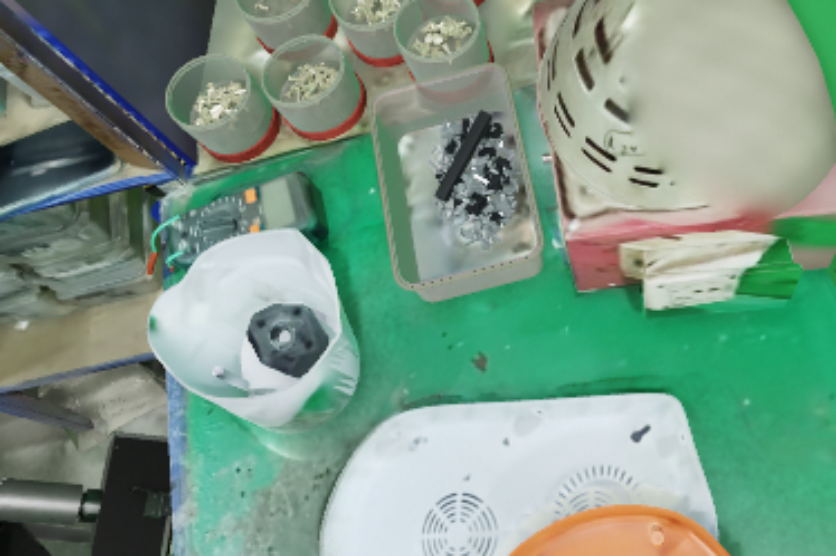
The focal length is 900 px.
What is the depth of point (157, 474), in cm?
105.1
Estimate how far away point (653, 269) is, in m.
0.66
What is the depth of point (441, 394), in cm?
74.1
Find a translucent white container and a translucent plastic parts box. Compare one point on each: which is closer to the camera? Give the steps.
Translucent white container: pixel (224, 331), depth ~ 75.4 cm
Translucent plastic parts box: pixel (439, 137), depth ~ 83.6 cm
Depths: 75.4 < 83.6
Closer: translucent white container
